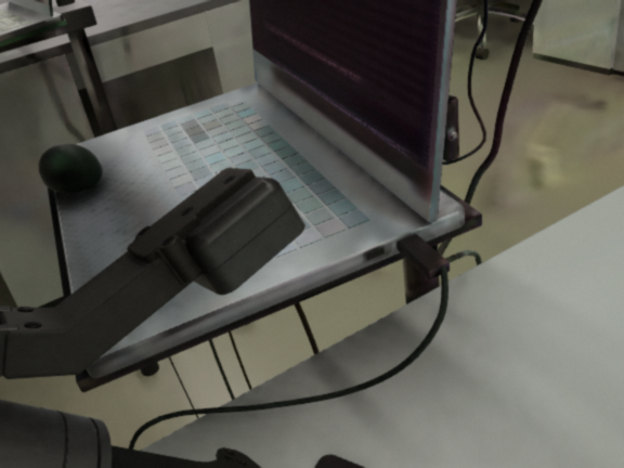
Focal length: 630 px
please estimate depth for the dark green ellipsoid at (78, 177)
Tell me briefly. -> It's about 53.4 cm away.
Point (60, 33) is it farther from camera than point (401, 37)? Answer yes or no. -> Yes
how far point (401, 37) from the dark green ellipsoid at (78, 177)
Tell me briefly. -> Around 30.3 cm.
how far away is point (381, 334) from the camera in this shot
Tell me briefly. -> 53.9 cm.
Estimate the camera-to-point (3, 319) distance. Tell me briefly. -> Somewhere near 20.1 cm.
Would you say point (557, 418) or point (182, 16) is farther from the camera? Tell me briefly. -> Point (182, 16) is further away.
